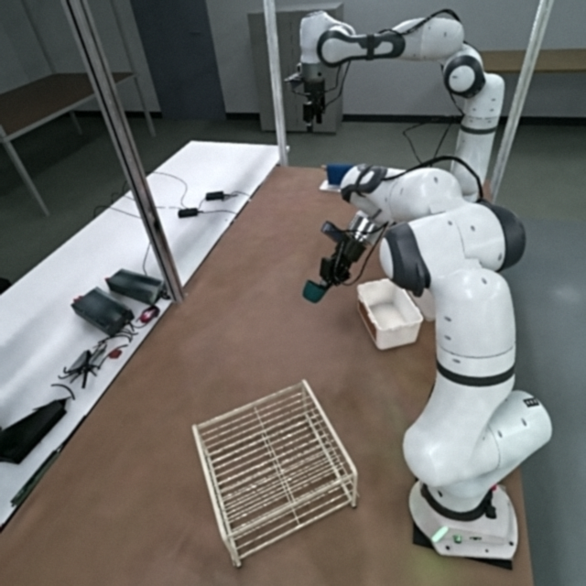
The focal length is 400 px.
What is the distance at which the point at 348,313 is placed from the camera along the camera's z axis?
141.3cm

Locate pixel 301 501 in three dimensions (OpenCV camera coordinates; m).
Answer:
(0.018, 0.424, 0.808)

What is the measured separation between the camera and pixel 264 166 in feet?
7.854

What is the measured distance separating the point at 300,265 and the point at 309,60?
73.0 centimetres

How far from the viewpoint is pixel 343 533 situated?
89.7 centimetres

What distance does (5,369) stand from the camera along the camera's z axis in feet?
4.398

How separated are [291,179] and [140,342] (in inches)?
50.75

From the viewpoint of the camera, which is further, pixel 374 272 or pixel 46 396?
pixel 374 272

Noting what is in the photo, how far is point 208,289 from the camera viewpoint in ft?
5.147

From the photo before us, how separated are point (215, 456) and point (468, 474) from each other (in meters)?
0.664

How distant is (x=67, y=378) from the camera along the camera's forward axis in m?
1.291

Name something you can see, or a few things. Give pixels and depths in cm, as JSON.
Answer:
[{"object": "teal cup", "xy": [309, 288], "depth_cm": 107.2}, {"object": "power supply", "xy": [136, 283], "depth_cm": 154.5}, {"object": "white wire rack", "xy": [352, 497], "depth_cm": 90.4}]

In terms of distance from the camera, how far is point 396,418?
1.096 metres

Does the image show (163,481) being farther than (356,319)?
No

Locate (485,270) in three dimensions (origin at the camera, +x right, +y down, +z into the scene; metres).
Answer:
(0.274, -0.032, 0.564)

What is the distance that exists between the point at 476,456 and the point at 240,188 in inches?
74.20

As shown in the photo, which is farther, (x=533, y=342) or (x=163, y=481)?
(x=533, y=342)

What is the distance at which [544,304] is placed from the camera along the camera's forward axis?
92.74 inches
